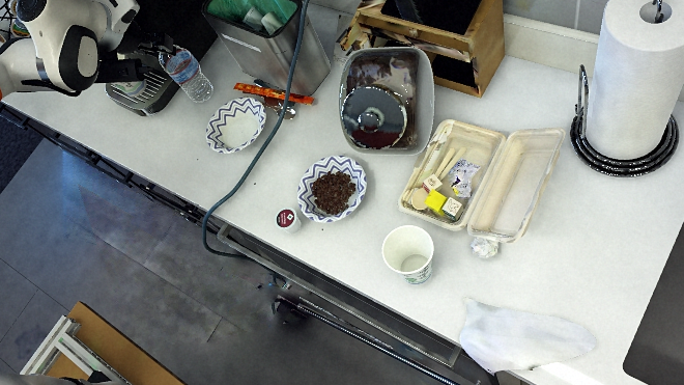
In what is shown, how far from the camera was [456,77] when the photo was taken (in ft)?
3.87

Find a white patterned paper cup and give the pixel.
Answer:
(415, 268)

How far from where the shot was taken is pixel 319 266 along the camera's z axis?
1.12 metres

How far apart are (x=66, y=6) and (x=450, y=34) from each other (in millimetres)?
672

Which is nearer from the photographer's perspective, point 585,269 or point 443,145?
point 585,269

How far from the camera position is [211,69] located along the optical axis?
4.758 feet

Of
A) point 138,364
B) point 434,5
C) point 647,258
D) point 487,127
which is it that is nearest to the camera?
point 647,258

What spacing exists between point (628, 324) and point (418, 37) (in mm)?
632

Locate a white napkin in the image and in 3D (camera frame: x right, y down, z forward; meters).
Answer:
[503,346], at (0.273, 0.260, 0.949)

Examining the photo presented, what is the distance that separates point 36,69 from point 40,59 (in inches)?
0.81

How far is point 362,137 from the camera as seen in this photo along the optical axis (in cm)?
107.1

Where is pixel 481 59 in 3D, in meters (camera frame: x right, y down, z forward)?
(0.270, -0.257, 1.093)

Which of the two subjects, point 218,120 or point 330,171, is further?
point 218,120

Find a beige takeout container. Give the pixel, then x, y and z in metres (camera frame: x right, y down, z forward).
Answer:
(501, 197), at (0.295, 0.010, 1.043)

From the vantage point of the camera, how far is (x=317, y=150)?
1.25m

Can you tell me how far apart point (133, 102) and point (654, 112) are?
1.16m

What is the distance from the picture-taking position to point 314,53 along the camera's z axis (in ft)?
4.10

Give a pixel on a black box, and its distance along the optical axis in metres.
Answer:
(408, 3), 1.001 metres

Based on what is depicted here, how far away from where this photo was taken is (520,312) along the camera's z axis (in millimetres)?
972

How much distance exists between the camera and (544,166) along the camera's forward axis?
1.00 metres

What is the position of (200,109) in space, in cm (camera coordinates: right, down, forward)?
(-35.3, -20.7, 140.1)

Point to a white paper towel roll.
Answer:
(661, 64)
